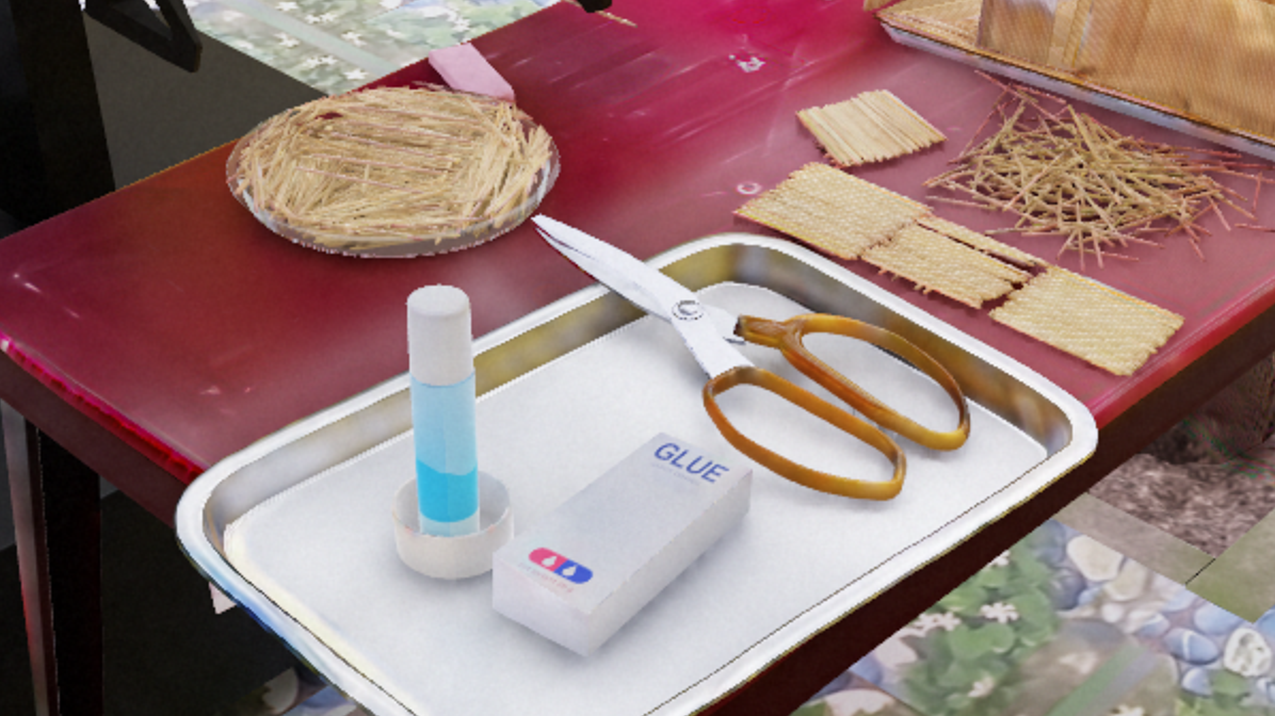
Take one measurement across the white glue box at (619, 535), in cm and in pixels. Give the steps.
Physical size ~ 4.7 cm
Endpoints: (580, 492), (665, 586)
Size in the image = sqrt((665 - 580)**2 + (586 - 492)**2) = 127 px
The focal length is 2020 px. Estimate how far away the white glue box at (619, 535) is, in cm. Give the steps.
Distance from the camera = focal length * physical size / size in the image = 2020 * 4.7 / 127 = 74.8 cm
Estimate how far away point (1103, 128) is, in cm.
100.9
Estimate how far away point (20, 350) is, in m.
0.849
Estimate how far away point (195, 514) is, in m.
0.734
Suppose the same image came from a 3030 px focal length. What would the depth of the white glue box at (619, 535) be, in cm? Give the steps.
Distance from the camera = focal length * physical size / size in the image = 3030 * 4.7 / 127 = 112.1 cm
